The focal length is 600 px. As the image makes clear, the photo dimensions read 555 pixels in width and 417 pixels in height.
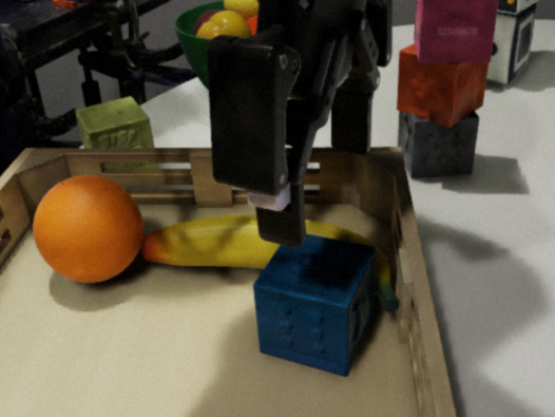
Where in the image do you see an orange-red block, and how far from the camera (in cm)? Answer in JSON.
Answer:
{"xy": [428, 81], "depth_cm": 47.5}

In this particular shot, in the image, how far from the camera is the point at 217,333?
0.377m

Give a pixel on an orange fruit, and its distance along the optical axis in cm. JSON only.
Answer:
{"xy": [95, 238], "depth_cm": 38.3}

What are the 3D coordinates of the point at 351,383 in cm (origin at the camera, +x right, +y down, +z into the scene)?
(4.1, 9.7, 34.0)

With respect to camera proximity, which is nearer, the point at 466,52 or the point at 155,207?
the point at 466,52

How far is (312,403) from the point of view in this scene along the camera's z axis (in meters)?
0.331

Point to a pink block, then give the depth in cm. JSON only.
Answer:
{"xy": [444, 3], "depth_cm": 43.0}

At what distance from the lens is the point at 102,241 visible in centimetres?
38.5

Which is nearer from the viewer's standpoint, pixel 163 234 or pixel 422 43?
pixel 163 234

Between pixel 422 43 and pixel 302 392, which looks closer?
pixel 302 392

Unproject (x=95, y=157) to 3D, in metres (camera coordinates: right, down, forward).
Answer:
(-0.143, -0.040, 0.477)

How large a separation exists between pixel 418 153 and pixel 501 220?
0.087m

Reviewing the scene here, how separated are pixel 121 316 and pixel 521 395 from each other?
9.55 inches

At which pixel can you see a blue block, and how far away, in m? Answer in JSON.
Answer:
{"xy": [311, 313], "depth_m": 0.329}

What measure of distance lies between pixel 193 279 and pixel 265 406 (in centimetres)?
11.7

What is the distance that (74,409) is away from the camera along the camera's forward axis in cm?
33.7

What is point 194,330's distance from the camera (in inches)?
14.95

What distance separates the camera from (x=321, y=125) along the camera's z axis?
252 millimetres

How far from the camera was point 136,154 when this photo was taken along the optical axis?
18.61 inches

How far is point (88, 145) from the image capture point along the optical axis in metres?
0.542

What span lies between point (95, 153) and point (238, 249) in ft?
0.503

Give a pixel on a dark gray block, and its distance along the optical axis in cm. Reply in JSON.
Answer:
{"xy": [431, 156], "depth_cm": 50.7}
